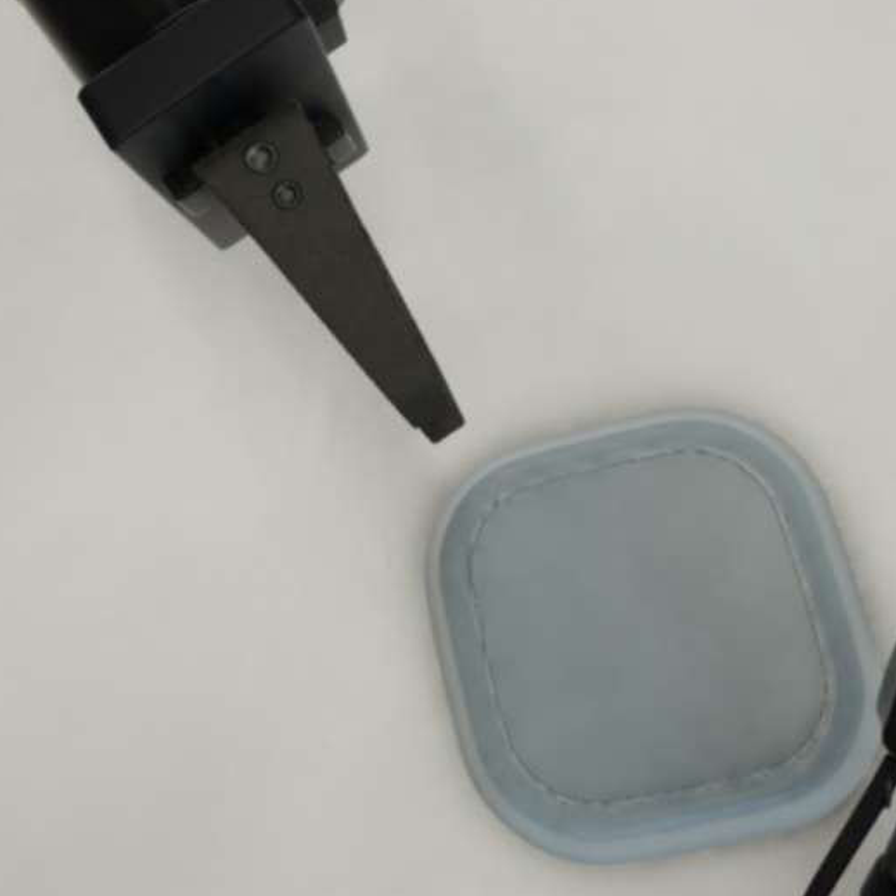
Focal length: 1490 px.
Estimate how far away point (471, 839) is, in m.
0.463
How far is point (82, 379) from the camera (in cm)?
54.2
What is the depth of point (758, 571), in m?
0.445
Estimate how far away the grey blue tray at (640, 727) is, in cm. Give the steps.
Physical size ≈ 12.8 cm
Edge pixels: (599, 424), (705, 849)
Apparent size = sqrt((705 - 599)^2 + (849 - 424)^2) = 438 px
Depth = focal length * physical size / apparent size = 1490 * 12.8 / 438 = 43.5 cm
